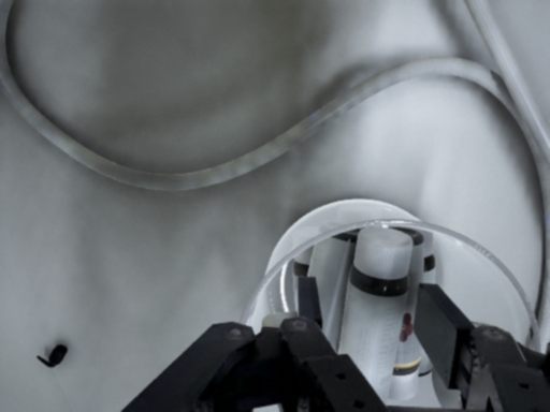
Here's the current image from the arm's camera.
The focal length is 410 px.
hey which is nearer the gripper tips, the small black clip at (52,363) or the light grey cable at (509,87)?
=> The light grey cable
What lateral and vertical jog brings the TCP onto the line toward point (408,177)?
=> 1.3 inches to the right, then 1.6 inches up
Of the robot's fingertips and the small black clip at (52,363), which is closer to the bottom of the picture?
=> The small black clip at (52,363)
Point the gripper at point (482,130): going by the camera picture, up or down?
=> Up
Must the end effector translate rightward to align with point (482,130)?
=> Yep
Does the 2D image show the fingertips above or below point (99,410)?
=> Above
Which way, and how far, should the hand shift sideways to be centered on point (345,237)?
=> 0.3 inches to the left
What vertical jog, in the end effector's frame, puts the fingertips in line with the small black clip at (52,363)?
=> 2.7 inches down
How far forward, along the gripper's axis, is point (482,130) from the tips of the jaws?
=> 2.3 inches
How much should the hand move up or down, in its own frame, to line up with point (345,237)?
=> 0.9 inches up
